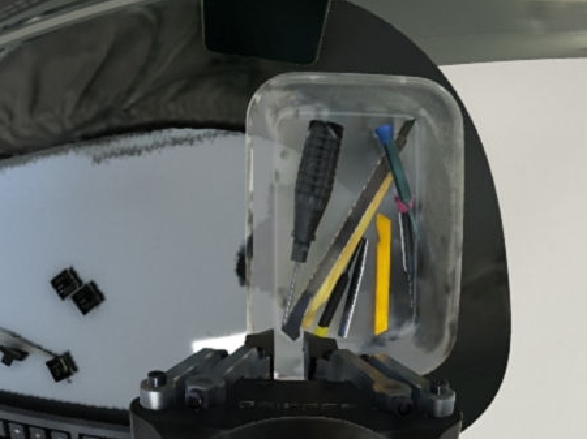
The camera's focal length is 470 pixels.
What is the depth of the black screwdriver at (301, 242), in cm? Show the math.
True size: about 12.2 cm
Edges: (283, 324), (328, 121)
Apparent size = sqrt((328 - 283)^2 + (324 - 121)^2) = 208 px
Depth = focal length * true size / apparent size = 470 * 12.2 / 208 = 27.6 cm
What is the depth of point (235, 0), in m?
0.233
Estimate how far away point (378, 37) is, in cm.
28.1
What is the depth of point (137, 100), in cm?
27.7
